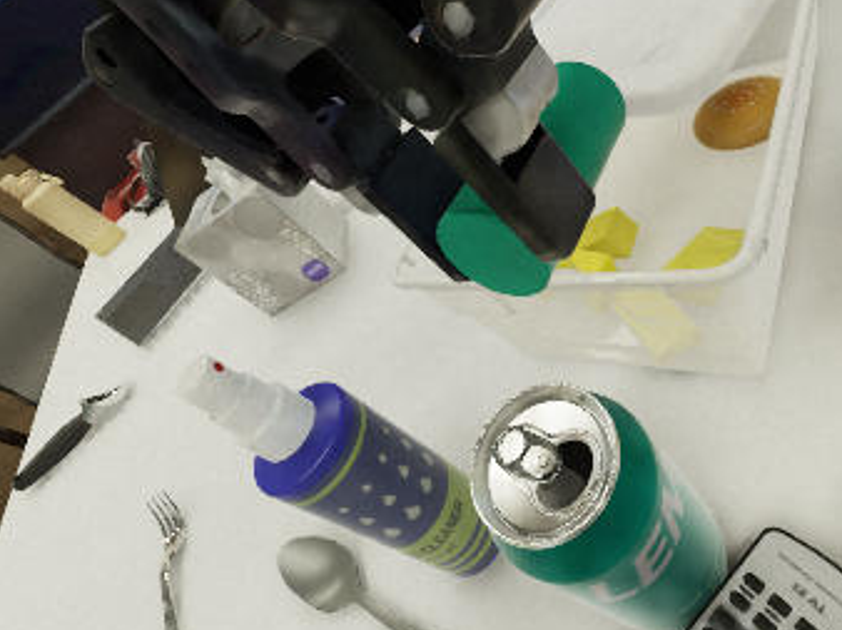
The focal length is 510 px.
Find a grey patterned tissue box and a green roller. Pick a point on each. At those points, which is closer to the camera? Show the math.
Grey patterned tissue box: pixel (227, 217), depth ≈ 51.5 cm
Green roller: pixel (511, 267), depth ≈ 12.0 cm
Comparison: 12.0 < 51.5
Closer: green roller
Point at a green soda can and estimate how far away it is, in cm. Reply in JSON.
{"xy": [629, 514], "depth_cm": 15.2}
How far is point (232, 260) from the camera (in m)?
0.547
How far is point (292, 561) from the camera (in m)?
0.335
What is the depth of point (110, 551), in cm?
48.8
